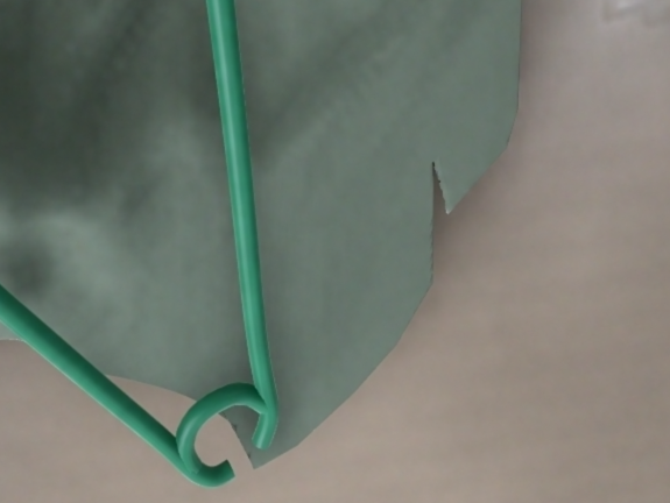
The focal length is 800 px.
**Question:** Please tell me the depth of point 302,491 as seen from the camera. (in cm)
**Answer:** 37.5 cm

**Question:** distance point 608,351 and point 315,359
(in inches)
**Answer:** 6.3 in

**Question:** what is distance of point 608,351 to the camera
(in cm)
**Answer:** 37.6 cm

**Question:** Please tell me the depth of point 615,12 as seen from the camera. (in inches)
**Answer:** 12.0 in

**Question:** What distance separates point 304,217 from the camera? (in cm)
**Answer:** 27.0 cm

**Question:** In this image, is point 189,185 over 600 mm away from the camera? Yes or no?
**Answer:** no

